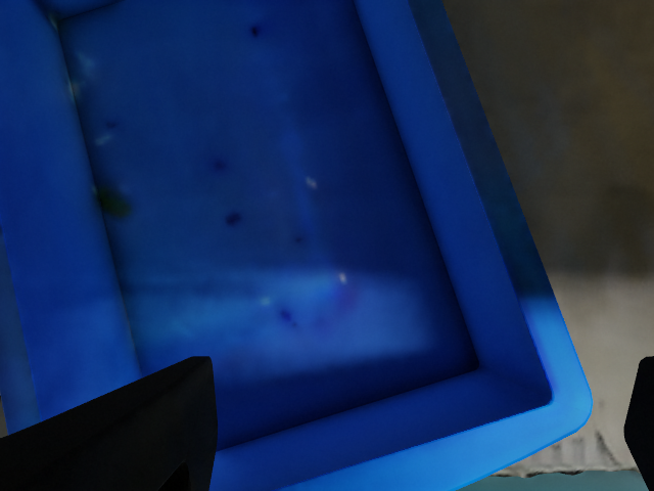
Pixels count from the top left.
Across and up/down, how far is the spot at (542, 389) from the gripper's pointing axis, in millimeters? 38mm right and 28mm down
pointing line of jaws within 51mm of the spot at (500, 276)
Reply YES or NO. YES
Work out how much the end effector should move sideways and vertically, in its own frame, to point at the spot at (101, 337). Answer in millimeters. 86mm left and 35mm down
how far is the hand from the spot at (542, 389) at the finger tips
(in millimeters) 63mm
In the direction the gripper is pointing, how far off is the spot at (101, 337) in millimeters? 79mm
